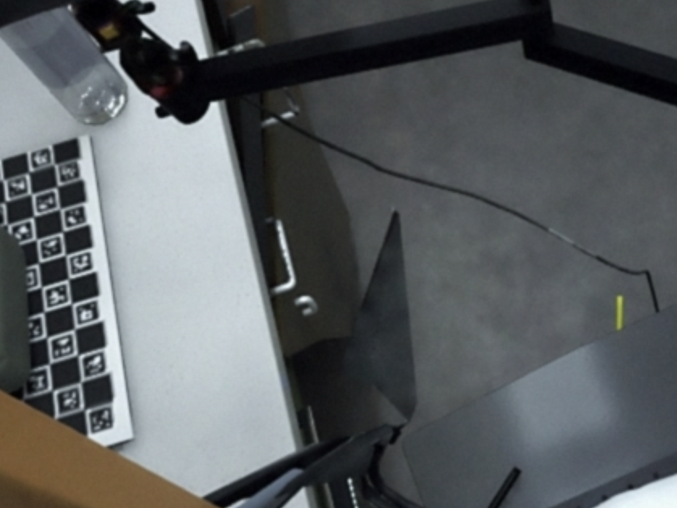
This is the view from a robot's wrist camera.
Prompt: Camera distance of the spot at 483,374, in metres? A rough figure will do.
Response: 1.75 metres

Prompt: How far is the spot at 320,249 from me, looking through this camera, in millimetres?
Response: 1453 millimetres

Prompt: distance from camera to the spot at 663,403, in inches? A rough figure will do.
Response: 32 inches

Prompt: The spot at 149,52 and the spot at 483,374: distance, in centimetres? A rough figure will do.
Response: 121 centimetres

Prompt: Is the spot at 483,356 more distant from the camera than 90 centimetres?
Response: yes

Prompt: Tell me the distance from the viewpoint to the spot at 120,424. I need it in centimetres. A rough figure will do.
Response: 91 centimetres

